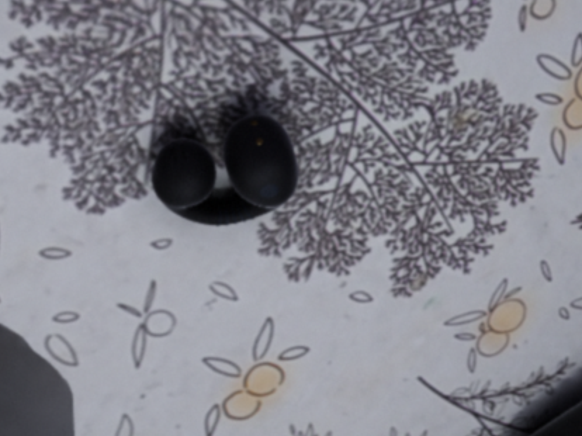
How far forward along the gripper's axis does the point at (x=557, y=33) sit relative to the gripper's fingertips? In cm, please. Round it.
13 centimetres

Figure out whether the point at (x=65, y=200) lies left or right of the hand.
Left

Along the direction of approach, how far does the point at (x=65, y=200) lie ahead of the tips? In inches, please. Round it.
4 inches

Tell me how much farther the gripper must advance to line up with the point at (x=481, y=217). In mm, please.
134 millimetres

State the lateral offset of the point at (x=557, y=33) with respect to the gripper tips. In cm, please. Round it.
Right: 6 centimetres

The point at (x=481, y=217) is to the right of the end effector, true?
Yes

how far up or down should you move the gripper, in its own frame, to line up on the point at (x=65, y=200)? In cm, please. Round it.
Down: 3 centimetres

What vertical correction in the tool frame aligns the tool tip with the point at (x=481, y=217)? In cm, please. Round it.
Down: 5 centimetres

